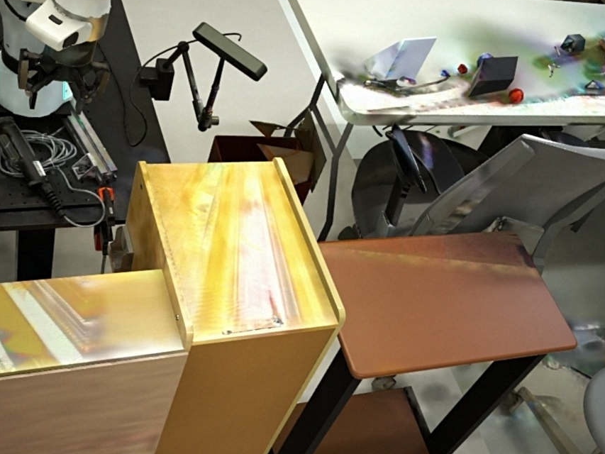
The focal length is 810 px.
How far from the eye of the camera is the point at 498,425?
2586 mm

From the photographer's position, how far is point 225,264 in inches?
54.94

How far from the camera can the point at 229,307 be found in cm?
134.0

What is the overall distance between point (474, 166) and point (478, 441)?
34.39 inches

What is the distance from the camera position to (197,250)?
55.08 inches

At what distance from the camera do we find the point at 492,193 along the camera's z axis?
2.00 meters

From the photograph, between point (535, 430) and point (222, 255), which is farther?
point (535, 430)

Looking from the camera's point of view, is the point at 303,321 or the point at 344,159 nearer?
the point at 303,321

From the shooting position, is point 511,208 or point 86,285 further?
point 511,208

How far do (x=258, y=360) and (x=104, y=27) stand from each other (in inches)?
23.73

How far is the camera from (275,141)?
7.883 feet

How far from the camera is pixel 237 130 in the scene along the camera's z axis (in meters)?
3.14

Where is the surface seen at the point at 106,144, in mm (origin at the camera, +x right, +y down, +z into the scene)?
(-457, -193, 1902)

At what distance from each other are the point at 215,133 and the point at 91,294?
184.8 cm

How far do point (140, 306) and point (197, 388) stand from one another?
0.20 meters

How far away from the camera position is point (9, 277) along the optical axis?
2433 mm

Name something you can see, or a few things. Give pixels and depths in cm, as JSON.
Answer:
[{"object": "enabling switch", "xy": [8, 138], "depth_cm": 173.8}, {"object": "pale angular panel", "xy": [417, 52], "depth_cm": 226.8}, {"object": "chair", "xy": [542, 198], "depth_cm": 204.1}]

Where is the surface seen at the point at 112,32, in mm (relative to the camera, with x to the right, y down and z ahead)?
(-506, -519, 2175)
